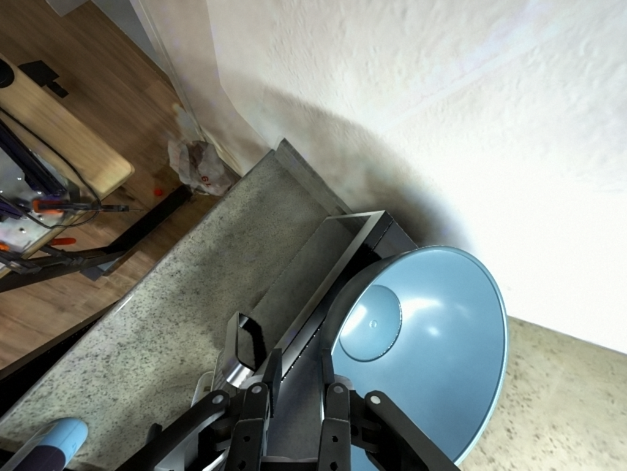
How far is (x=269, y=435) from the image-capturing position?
292mm

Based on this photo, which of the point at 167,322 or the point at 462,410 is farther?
the point at 167,322

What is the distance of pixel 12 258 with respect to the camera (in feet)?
1.300

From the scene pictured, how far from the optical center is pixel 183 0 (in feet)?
1.043

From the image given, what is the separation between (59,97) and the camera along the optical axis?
100.0 cm

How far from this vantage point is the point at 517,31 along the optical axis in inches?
5.13

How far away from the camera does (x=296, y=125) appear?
38.4 cm

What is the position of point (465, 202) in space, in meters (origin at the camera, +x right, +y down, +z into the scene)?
(0.208, -0.046, 0.264)

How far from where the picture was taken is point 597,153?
0.149m

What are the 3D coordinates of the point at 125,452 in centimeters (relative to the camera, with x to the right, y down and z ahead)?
(-44.6, 51.6, 45.7)

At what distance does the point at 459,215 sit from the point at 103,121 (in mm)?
1695

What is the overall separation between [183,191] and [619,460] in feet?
5.111

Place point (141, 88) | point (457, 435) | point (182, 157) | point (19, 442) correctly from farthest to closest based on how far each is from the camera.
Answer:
point (141, 88), point (182, 157), point (19, 442), point (457, 435)

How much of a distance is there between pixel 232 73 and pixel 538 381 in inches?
31.59

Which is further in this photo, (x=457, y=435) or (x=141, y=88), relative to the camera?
(x=141, y=88)

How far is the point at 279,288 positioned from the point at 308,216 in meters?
0.233

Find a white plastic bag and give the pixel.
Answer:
(208,167)

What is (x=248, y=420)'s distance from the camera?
0.083 metres
